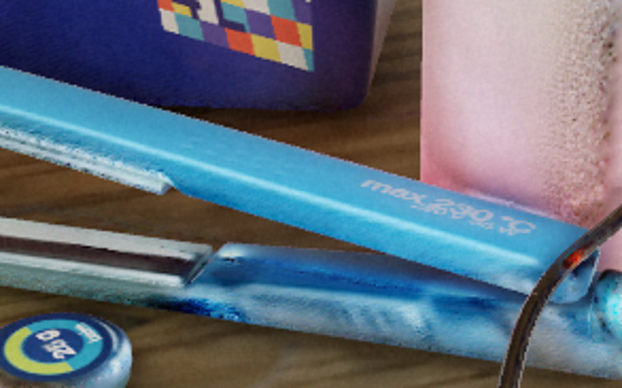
So how far away from us is the blue hair straightener at pixel (463, 300) in this picture? 487 mm
Distance from the blue hair straightener at pixel (463, 300) to the small round tin at pixel (24, 353)? 128 mm
How far does the spot at pixel (330, 227) sit from the spot at pixel (24, 359)? 96 mm
Determine whether the small round tin at pixel (24, 353) is located at a distance greater than 800 mm from the camera. Return a boolean. false
What is the distance between the camera and the spot at pixel (374, 350)? 501 mm
Which of the spot at pixel (308, 102) and the spot at pixel (204, 181) is at the greater distance from the camera? the spot at pixel (308, 102)
For this image, determine the depth of the spot at pixel (24, 359). 476 mm
